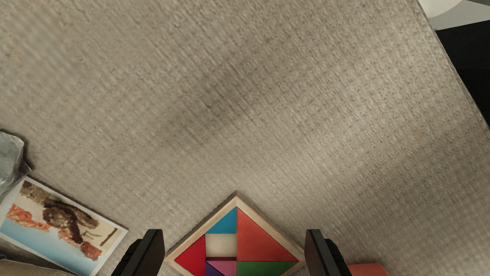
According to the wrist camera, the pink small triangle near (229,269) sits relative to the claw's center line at 126 millimeters down.
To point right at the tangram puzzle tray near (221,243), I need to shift 21 millimeters to the left and 95 millimeters down.
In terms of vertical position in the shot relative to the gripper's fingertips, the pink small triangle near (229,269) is further down.
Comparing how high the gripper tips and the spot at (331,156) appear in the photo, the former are lower.
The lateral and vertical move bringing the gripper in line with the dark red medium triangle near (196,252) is 49 millimeters to the left and 103 millimeters down.
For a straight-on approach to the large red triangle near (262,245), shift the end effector 27 millimeters to the right and 92 millimeters down.
